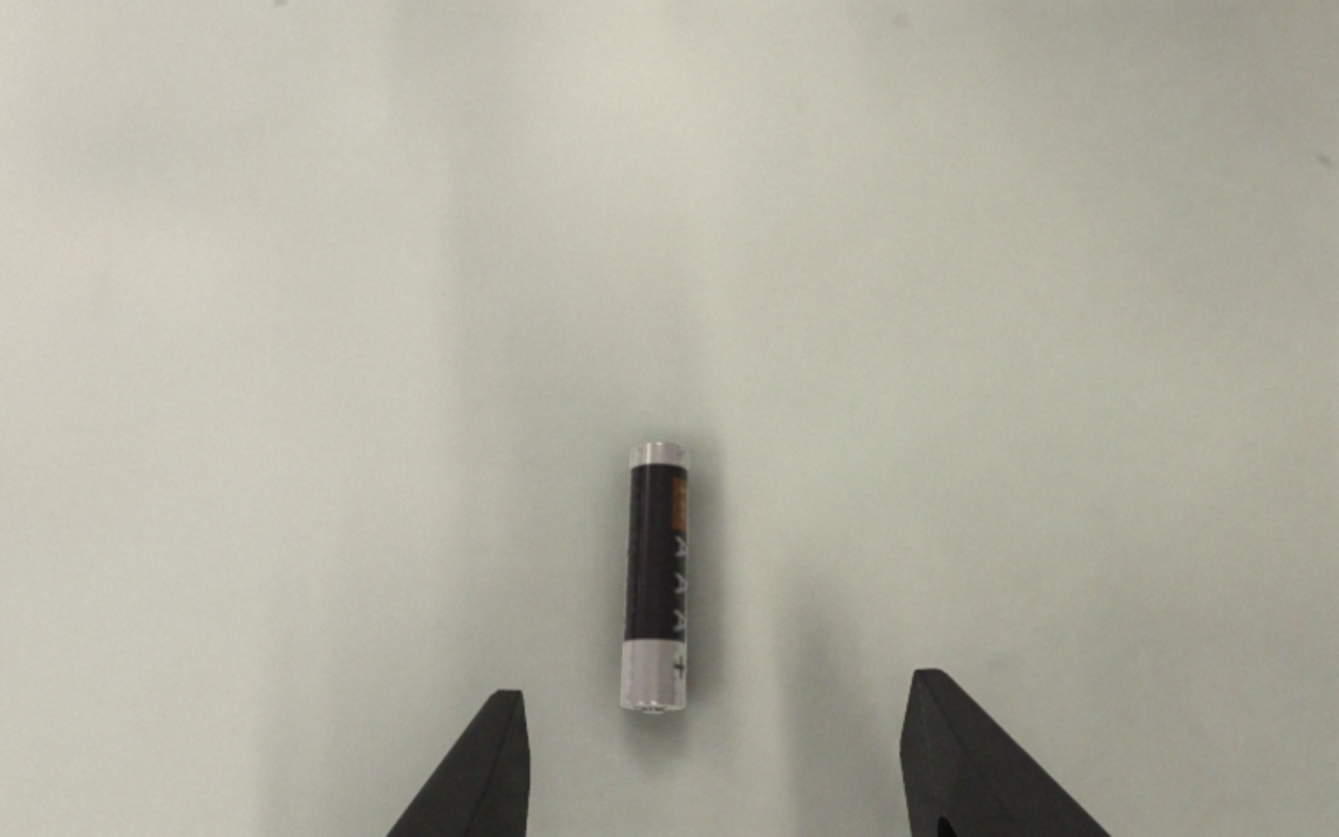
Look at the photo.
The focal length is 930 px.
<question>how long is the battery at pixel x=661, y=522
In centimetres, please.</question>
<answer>around 4.4 cm</answer>
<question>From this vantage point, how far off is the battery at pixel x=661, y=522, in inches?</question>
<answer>around 6.0 in</answer>
